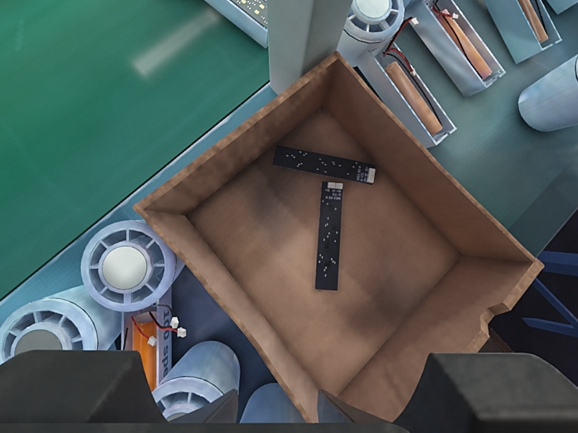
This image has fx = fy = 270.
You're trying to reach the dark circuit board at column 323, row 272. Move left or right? right
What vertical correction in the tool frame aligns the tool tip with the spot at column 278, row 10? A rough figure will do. 20 centimeters up
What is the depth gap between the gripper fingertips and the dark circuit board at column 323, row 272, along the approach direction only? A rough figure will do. 10 centimeters
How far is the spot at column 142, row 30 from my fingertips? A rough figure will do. 33 centimeters
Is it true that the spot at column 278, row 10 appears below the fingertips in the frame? no
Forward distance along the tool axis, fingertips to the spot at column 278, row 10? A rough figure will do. 7 centimeters
